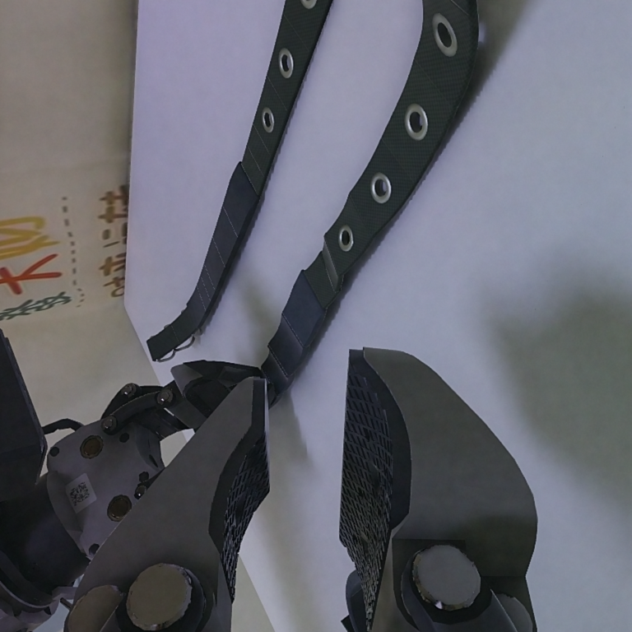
Input: Is the black dog collar @ column 434, row 84 less than 90 mm out from the lens?
Output: no
Input: Work out how far point column 239, row 414 is from the black dog collar @ column 434, row 84. In millimeters, please.
Output: 94 mm
Input: how far is point column 559, row 103 from point column 474, row 122 in real life
In millimeters, please.
Output: 23 mm
Input: Work out how far point column 621, row 615 is from the camera's viewpoint. In millimeters, please.
Output: 148 mm
Input: Please give distance of point column 558, row 102 from point column 437, row 0. In millimeters, please.
Output: 34 mm
Input: what is distance of point column 437, row 0 to the camera
In millimeters, please.
Output: 110 mm
Input: In terms of depth, which comes first from the camera: point column 581, row 58 or point column 474, row 122?
Output: point column 581, row 58
